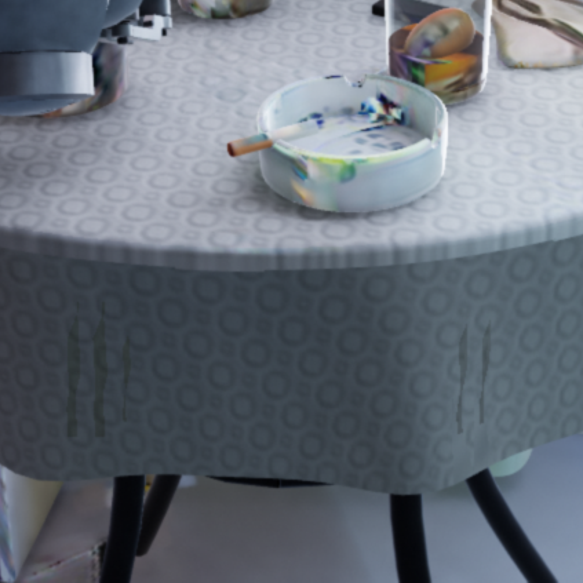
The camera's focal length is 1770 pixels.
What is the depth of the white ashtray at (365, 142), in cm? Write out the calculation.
Real size ≈ 8.0 cm
Opposite edges: (275, 142), (446, 142)
Size in pixels = 446 - 275 = 171 px
Depth = focal length * real size / size in pixels = 1770 * 8.0 / 171 = 82.8 cm
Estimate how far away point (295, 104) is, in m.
0.871
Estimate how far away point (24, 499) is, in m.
1.554
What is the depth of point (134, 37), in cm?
83.0
